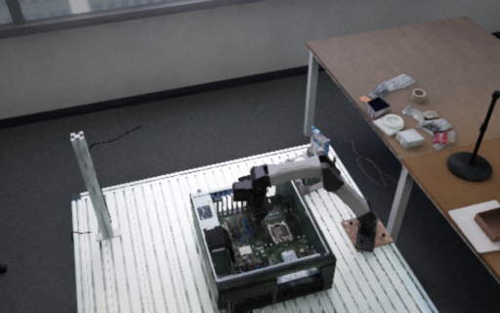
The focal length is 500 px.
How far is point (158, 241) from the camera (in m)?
1.973
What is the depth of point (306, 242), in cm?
192.8
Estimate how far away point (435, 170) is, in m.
2.358
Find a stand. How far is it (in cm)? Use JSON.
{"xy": [464, 161], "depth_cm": 236.8}
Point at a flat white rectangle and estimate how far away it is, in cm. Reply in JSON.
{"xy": [478, 239], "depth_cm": 204.4}
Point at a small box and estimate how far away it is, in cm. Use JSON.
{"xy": [406, 135], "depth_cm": 249.4}
